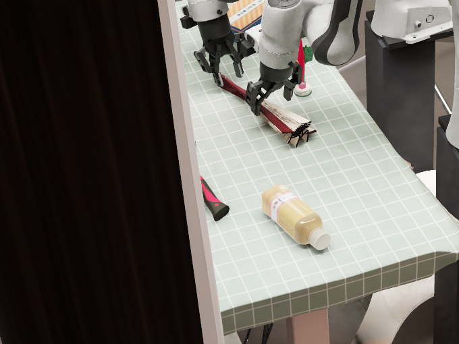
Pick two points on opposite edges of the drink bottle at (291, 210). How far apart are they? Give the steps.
Real size ~ 6.8 cm
Edges: (279, 225), (301, 200)
Size in pixels = sqrt((301 - 279)**2 + (225 - 200)**2) = 33 px
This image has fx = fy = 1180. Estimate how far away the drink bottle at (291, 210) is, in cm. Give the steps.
Distance = focal length * real size / size in pixels = 1180 * 6.8 / 33 = 243.2 cm
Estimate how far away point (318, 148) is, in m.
2.65
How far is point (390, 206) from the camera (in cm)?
247.3
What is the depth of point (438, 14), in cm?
296.8
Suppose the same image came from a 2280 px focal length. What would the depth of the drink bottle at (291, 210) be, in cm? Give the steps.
Distance = focal length * real size / size in pixels = 2280 * 6.8 / 33 = 469.8 cm
